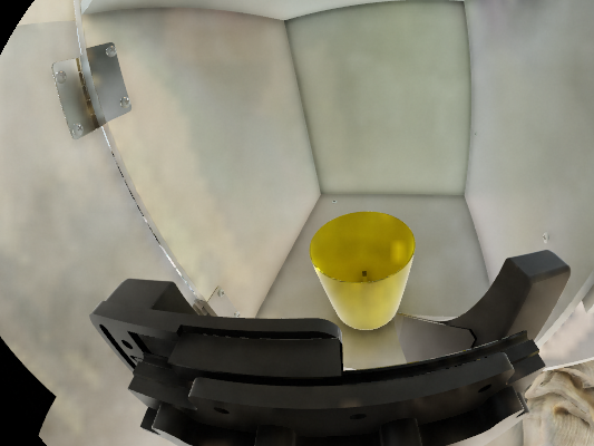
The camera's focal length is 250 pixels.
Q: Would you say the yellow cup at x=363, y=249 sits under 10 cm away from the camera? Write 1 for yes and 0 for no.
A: 0
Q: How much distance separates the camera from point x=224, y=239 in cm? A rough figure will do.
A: Somewhere near 20 cm.
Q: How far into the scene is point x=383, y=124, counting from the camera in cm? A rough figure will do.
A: That's 30 cm.
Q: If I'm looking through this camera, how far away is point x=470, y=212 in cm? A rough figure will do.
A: I'd say 28 cm.
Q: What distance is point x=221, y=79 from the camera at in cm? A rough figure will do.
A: Somewhere near 18 cm.
